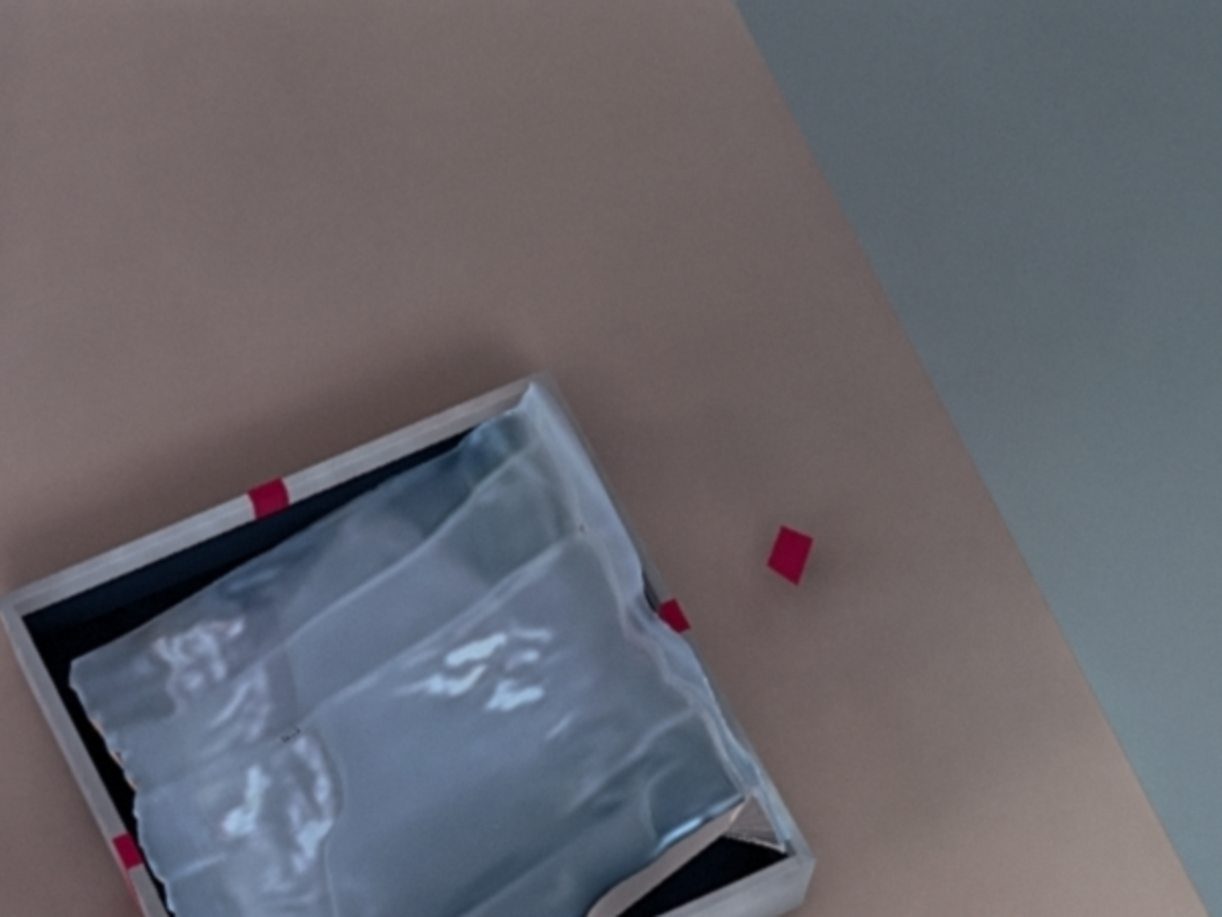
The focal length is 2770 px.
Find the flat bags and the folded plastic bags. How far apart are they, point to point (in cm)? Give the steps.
Flat bags: at (565, 691), depth ≈ 80.6 cm
Folded plastic bags: at (157, 720), depth ≈ 80.5 cm
Difference in the image plane ≈ 11.9 cm
Depth difference = 80.6 - 80.5 = 0.1 cm
Straight-line distance = √(difference in the image plane² + depth difference²) = √(11.9² + 0.1²) = 11.9 cm
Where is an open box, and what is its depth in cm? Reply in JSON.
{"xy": [98, 604], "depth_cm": 81.5}
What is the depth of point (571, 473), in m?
0.821
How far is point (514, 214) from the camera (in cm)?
91.3
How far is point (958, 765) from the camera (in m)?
0.847
